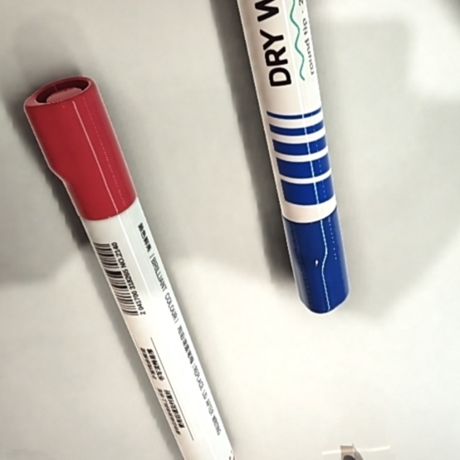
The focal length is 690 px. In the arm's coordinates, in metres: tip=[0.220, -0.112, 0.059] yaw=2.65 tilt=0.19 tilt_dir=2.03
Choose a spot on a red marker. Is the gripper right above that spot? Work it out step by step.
Red marker: pixel (152, 335)
Going straight down, the gripper lands at: (148, 199)
Offset right in the image ≈ -0.003 m
Offset up in the image ≈ -0.032 m
Image right, in the arm's axes = (cos(yaw), sin(yaw)) = (cos(2.65), sin(2.65)) = (-0.882, 0.472)
Image up, in the arm's axes = (-sin(yaw), cos(yaw)) = (-0.472, -0.882)
Move = offset right × image right + offset up × image up = -0.003 × (-0.882, 0.472) + (-0.032) × (-0.472, -0.882) = (0.018, 0.027) m
New position = tip + move = (0.220, -0.112) + (0.018, 0.027) = (0.238, -0.085) m
Distance to move = √(0.018² + 0.027²) = 0.032 m
Lined up (within 0.02 m)? 0.032 ≥ 0.02, so no
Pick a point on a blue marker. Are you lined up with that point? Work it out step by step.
Blue marker: pixel (286, 28)
Going straight down, the gripper lands at: (148, 199)
Offset right in the image ≈ 0.034 m
Offset up in the image ≈ 0.047 m
Image right, in the arm's axes = (cos(yaw), sin(yaw)) = (cos(2.65), sin(2.65)) = (-0.882, 0.472)
Image up, in the arm's axes = (-sin(yaw), cos(yaw)) = (-0.472, -0.882)
Move = offset right × image right + offset up × image up = 0.034 × (-0.882, 0.472) + 0.047 × (-0.472, -0.882) = (-0.052, -0.025) m
New position = tip + move = (0.220, -0.112) + (-0.052, -0.025) = (0.168, -0.137) m
Distance to move = √((-0.052)² + (-0.025)²) = 0.058 m
Lined up (within 0.02 m)? 0.058 ≥ 0.02, so no
